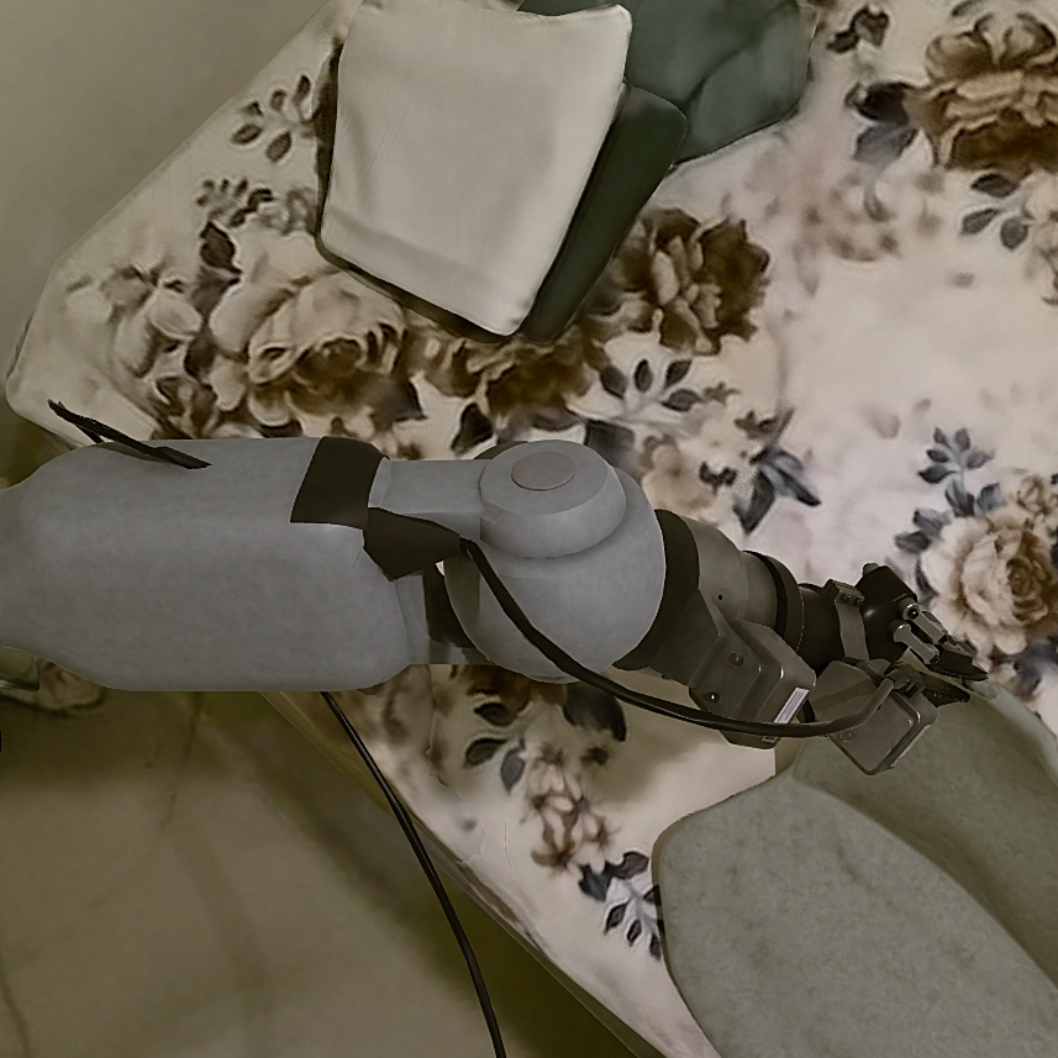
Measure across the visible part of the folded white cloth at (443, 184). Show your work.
Real size ≈ 23.7 cm
Endpoints: (408, 291), (501, 11)
Size in the image = √((501 - 408)² + (291 - 11)²) = 295 px
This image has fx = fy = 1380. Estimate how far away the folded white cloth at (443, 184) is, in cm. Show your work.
Distance from the camera = focal length × real size / size in the image = 1380 × 23.7 / 295 = 110.9 cm
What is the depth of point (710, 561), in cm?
60.3
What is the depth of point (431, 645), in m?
0.600
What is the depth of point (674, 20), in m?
1.155
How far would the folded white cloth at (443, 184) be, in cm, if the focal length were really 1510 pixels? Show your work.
Distance from the camera = focal length × real size / size in the image = 1510 × 23.7 / 295 = 121.3 cm
